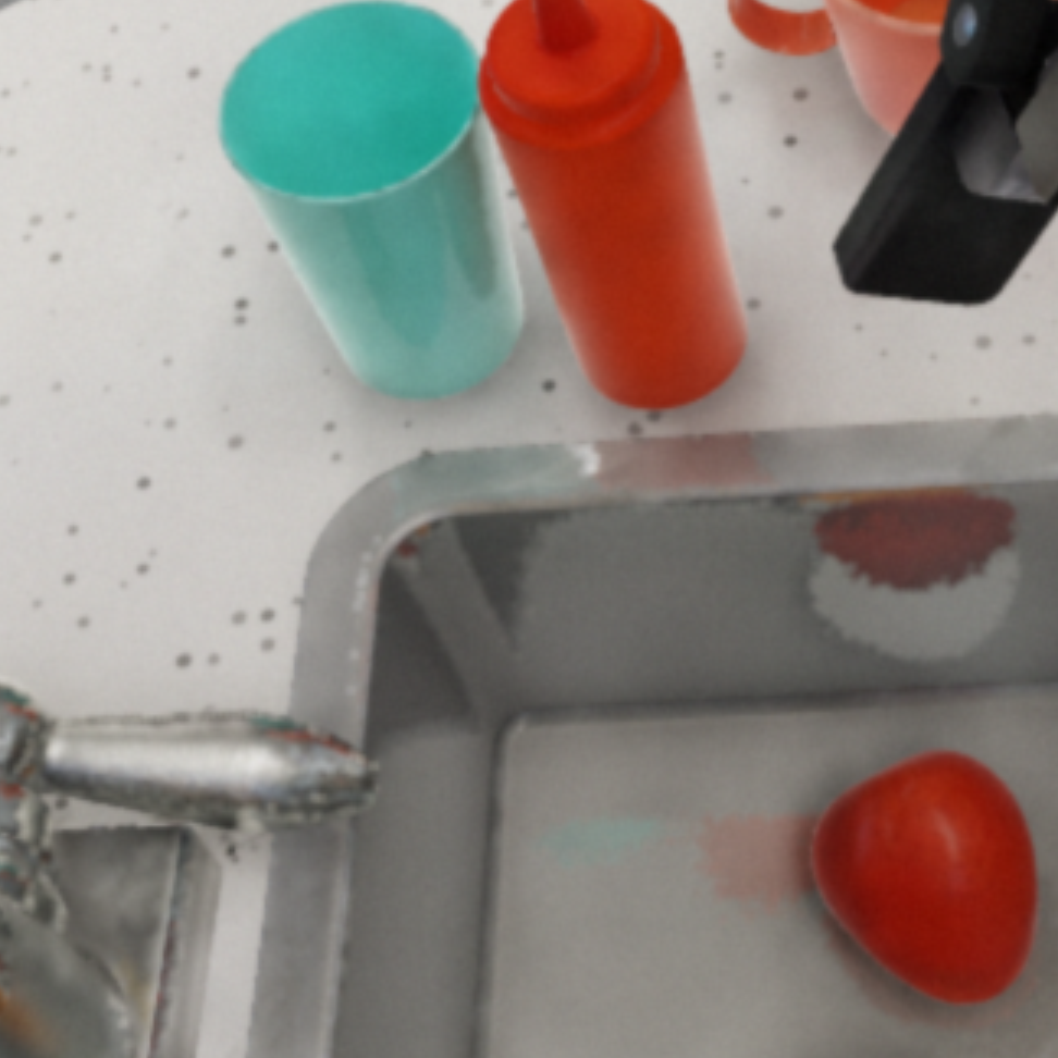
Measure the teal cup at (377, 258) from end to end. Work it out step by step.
Actual span: about 7.6 cm
Edge pixels: (332, 3), (403, 398)
Span in the image = sqrt((403 - 332)^2 + (398 - 3)^2) = 401 px
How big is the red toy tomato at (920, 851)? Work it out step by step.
Actual span: about 4.8 cm
Edge pixels: (880, 770), (994, 998)
Span in the image = sqrt((994 - 880)^2 + (998 - 770)^2) = 255 px
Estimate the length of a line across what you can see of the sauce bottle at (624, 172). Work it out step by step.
Actual span: about 3.3 cm
Edge pixels: (522, 207), (705, 146)
Span in the image = sqrt((705 - 522)^2 + (207 - 146)^2) = 193 px
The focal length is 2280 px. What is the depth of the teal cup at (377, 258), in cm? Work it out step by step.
Depth = focal length * actual span / span in the image = 2280 * 7.6 / 401 = 43.2 cm
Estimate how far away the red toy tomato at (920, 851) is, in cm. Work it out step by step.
Depth = focal length * actual span / span in the image = 2280 * 4.8 / 255 = 42.9 cm
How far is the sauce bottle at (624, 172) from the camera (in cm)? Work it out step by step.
Depth = focal length * actual span / span in the image = 2280 * 3.3 / 193 = 39.0 cm
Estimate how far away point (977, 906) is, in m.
0.418
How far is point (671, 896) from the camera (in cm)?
45.5
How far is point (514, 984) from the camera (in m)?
0.449
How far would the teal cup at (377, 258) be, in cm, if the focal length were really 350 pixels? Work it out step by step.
Depth = focal length * actual span / span in the image = 350 * 7.6 / 401 = 6.6 cm
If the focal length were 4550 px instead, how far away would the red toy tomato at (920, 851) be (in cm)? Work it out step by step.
Depth = focal length * actual span / span in the image = 4550 * 4.8 / 255 = 85.6 cm
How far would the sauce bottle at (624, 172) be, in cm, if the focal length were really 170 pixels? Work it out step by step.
Depth = focal length * actual span / span in the image = 170 * 3.3 / 193 = 2.9 cm
